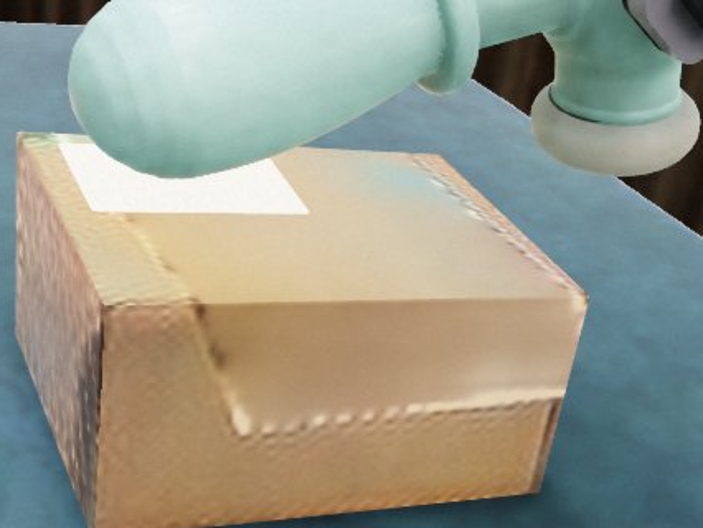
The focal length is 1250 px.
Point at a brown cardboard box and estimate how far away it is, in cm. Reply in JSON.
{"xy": [226, 362], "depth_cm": 26.6}
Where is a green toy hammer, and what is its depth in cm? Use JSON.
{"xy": [184, 83], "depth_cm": 18.9}
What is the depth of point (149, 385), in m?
0.261
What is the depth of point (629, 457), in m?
0.354
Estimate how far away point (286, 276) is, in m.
0.275
